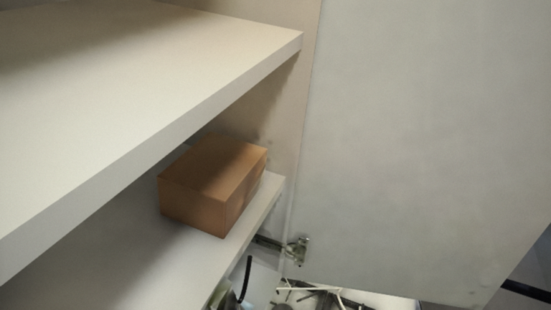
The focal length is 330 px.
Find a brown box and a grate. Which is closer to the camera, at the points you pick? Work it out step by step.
Brown box: pixel (189, 184), depth ≈ 36.8 cm
Grate: pixel (318, 293), depth ≈ 110.0 cm
Comparison: 36.8 < 110.0
Answer: brown box
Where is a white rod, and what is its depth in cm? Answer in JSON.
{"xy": [329, 288], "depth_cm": 110.2}
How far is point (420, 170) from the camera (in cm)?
45.8
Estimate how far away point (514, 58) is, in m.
0.363
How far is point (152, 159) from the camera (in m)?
0.182
